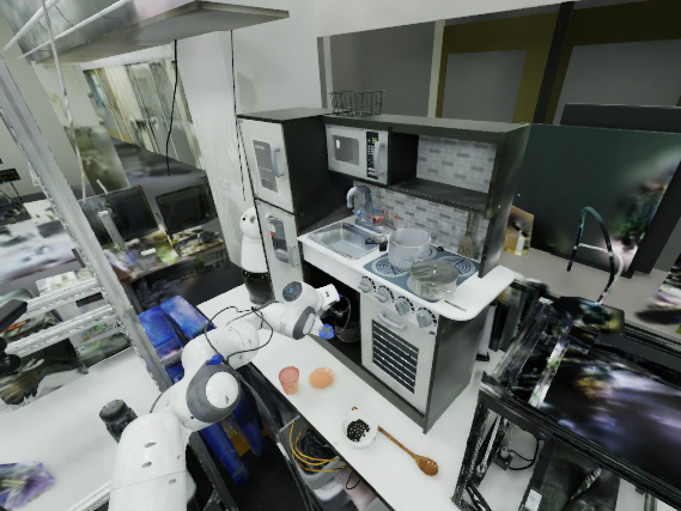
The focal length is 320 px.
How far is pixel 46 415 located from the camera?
1.313 metres

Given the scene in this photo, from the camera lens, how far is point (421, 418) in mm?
975

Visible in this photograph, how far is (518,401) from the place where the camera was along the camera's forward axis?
575 mm

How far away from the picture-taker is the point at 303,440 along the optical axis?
4.222 ft

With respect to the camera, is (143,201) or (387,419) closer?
(387,419)

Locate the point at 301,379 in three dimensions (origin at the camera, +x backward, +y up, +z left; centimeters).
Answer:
(-122.7, -48.5, 15.2)

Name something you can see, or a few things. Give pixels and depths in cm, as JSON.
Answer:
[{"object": "white bowl", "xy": [348, 417], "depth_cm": 103.8}, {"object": "oven door", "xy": [389, 332], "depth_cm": 97.2}, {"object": "large screen", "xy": [663, 219], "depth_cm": 81.6}, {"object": "white appliance door", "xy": [271, 137], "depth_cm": 104.2}]

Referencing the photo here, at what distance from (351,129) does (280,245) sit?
57.6 centimetres

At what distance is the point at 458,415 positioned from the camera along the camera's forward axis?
3.445 feet

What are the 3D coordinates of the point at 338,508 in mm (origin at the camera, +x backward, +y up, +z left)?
(-1309, -1071, 9)

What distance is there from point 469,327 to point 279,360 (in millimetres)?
787

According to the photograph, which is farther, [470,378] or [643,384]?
[470,378]

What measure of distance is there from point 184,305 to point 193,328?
164 millimetres

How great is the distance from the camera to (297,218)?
1114 millimetres

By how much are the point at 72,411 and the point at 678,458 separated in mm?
1883

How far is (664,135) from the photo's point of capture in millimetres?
750

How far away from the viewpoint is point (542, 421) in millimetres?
532
